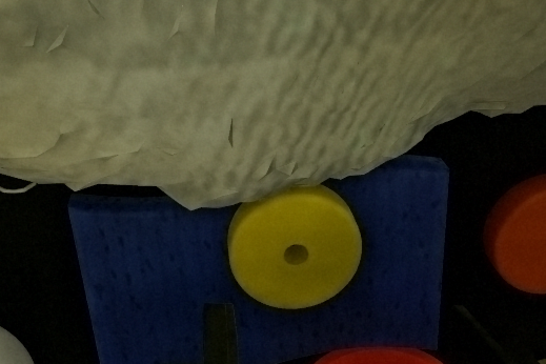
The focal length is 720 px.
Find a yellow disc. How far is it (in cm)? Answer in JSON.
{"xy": [259, 275], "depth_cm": 19.7}
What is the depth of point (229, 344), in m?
0.141
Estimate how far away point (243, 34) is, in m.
0.157
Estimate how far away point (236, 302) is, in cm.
21.4
